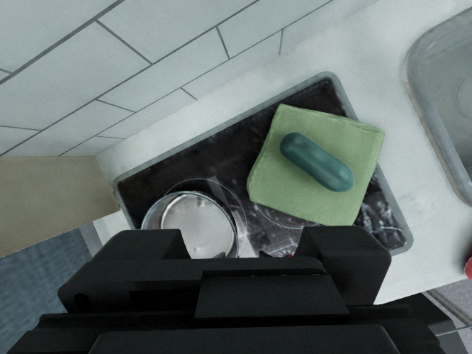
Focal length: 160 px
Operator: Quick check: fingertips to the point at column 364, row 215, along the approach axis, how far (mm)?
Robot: 22 millimeters
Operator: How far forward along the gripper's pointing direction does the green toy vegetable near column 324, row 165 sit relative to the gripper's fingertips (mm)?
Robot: 12 millimeters
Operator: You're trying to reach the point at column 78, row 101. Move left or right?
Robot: Left
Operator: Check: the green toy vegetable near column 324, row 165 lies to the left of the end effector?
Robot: No
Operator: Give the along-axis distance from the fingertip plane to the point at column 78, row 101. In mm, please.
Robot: 11 millimeters
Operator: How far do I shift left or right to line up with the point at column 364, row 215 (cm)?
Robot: Right 12 centimeters
